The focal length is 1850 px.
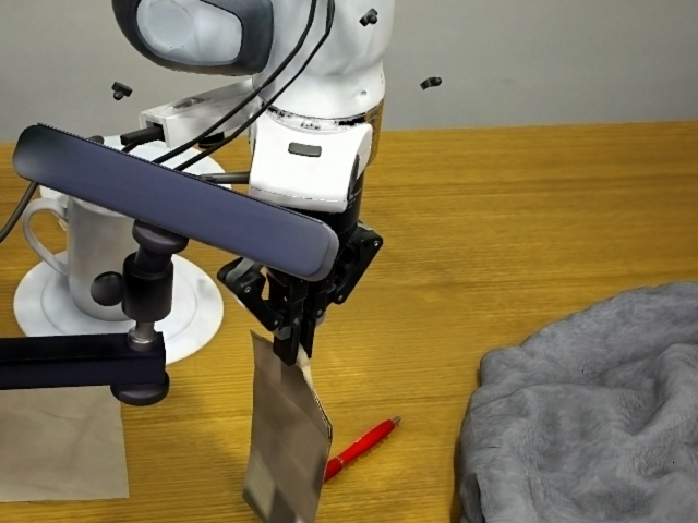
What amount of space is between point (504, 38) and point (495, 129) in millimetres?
171

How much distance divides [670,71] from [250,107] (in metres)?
1.05

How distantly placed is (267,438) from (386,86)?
0.81 m

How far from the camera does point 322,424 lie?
133.5 cm

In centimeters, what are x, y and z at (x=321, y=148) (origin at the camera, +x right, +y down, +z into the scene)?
(-1.8, -7.2, 118.6)

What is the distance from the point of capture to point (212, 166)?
189.0 cm

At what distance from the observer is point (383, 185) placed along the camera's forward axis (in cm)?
189.9

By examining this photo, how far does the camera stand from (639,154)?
6.569ft

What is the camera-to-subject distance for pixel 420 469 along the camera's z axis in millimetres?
1554

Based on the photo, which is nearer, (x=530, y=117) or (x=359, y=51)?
(x=359, y=51)

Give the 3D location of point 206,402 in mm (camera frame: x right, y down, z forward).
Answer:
(-122, 121, 1595)

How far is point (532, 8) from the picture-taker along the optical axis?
83.58 inches

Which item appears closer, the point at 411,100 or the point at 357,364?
the point at 357,364

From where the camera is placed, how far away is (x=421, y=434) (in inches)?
62.61

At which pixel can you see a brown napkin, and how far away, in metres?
[298,479], 1.386 metres

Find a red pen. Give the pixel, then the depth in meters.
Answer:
[374,436], 1.563 meters

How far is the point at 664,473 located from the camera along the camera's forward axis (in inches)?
60.85

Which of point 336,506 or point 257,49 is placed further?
point 336,506

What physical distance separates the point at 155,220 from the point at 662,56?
53.25 inches
